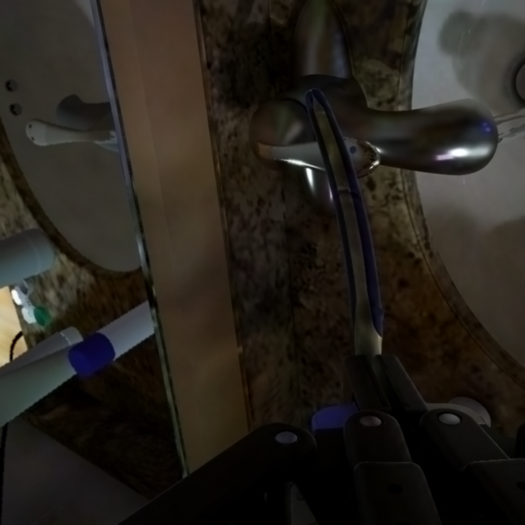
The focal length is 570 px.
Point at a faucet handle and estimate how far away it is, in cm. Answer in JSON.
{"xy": [276, 150], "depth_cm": 32.6}
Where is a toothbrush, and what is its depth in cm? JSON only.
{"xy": [337, 156], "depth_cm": 21.1}
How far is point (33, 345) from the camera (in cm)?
33.8
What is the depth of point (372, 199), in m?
0.434
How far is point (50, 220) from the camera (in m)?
0.332
